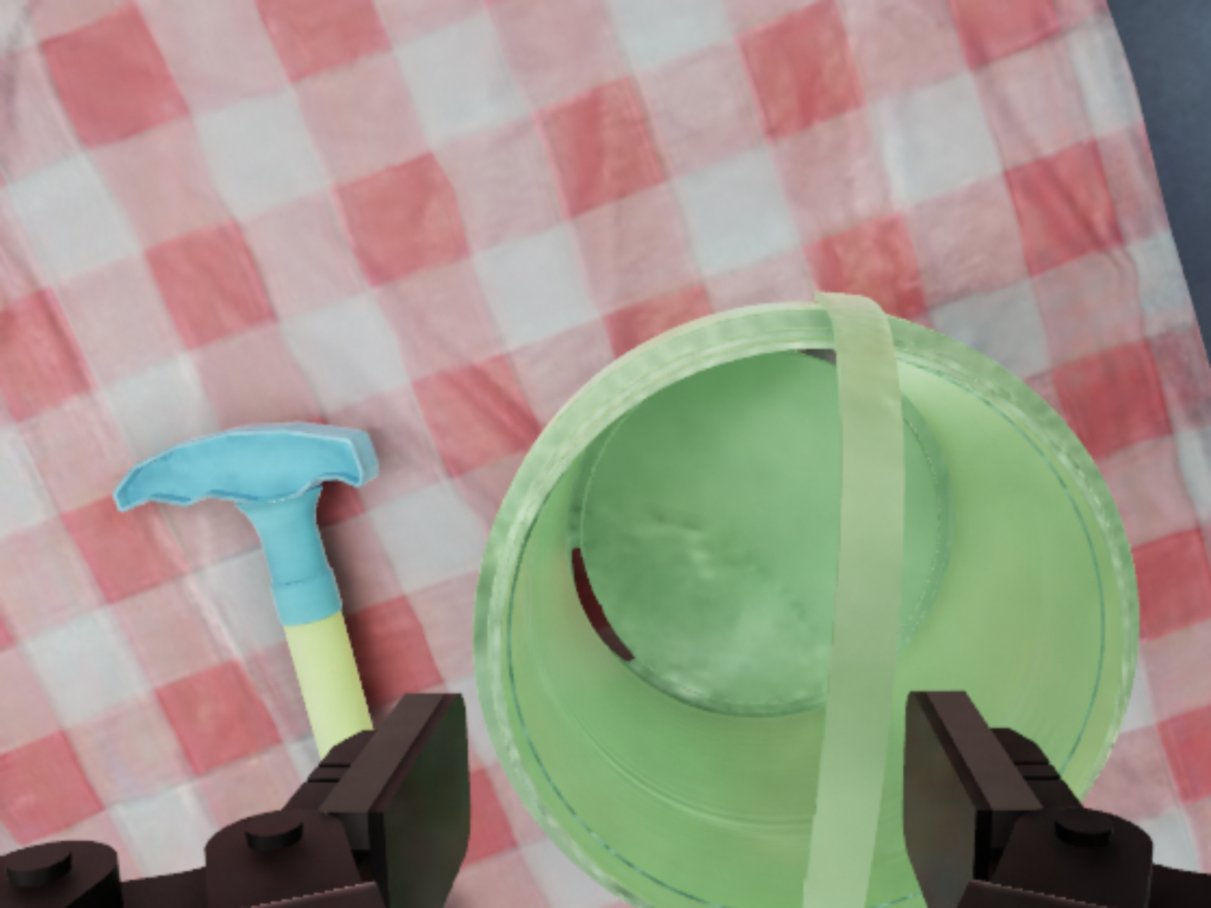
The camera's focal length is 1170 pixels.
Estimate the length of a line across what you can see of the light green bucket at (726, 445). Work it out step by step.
Physical span ≈ 14.2 cm
Edge pixels: (550, 840), (1048, 404)
Apparent span = √((1048 − 550)² + (840 − 404)²) = 662 px
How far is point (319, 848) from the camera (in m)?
0.104
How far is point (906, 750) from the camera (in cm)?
15.0
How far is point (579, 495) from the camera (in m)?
0.360
